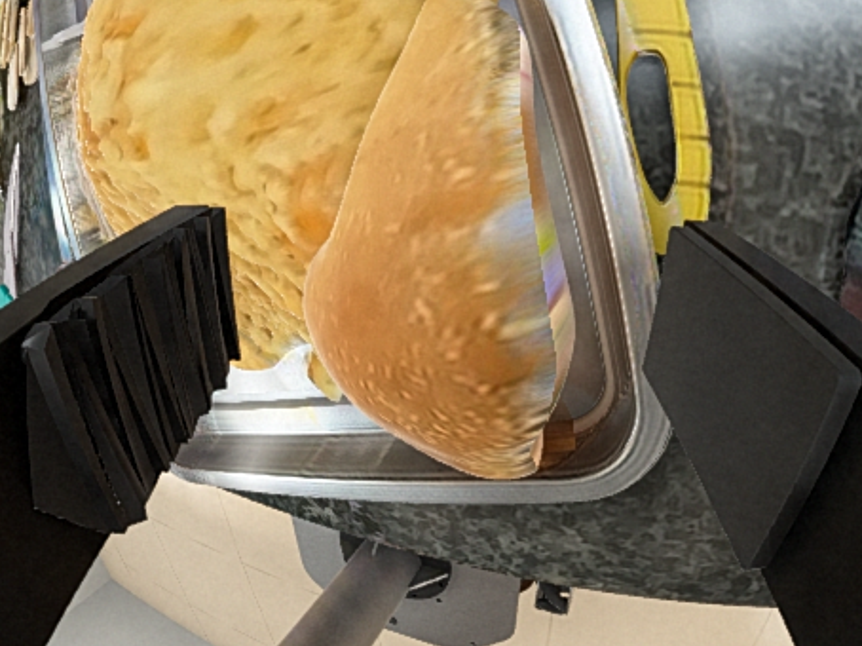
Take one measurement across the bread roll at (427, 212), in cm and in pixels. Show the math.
Physical size: about 6.0 cm
Edges: (345, 186), (561, 255)
Apparent size = sqrt((561 - 345)^2 + (255 - 186)^2) = 227 px
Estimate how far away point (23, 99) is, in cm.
28.0
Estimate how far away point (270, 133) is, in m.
0.155
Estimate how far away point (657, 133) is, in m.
0.149
